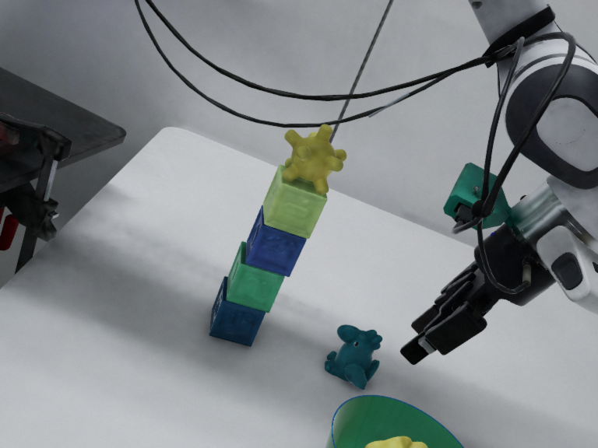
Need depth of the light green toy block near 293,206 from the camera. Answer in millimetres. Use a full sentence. The camera sees the light green toy block near 293,206 at a depth of 715 mm.
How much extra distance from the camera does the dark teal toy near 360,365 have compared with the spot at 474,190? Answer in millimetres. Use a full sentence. The distance from the camera to the dark teal toy near 360,365 exceeds that to the spot at 474,190 by 203 mm.
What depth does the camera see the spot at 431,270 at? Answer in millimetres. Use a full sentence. The camera sees the spot at 431,270 at a depth of 1200 mm.
